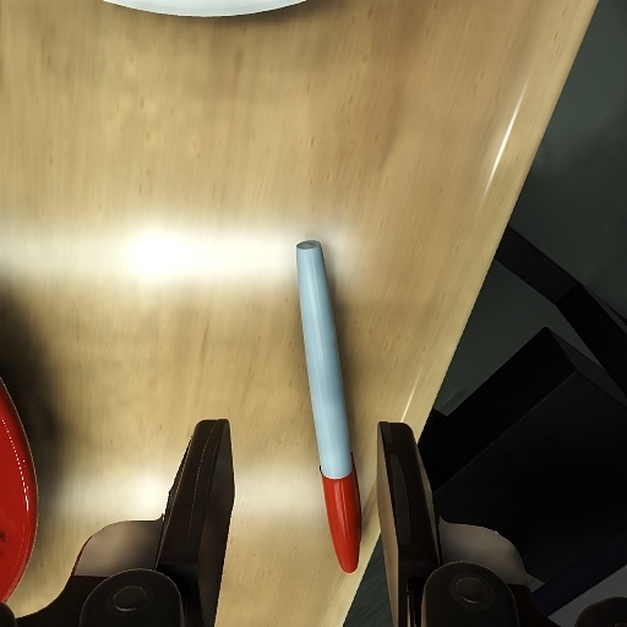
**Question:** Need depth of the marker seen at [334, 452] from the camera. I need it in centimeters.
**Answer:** 19.6

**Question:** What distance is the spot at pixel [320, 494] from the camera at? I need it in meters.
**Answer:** 0.223

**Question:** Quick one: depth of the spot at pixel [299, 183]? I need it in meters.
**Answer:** 0.163

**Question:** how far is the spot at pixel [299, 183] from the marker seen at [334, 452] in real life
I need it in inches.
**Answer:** 3.6

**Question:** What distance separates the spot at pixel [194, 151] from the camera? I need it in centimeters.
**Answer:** 15.9

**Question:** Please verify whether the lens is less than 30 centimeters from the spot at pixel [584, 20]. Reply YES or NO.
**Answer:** YES

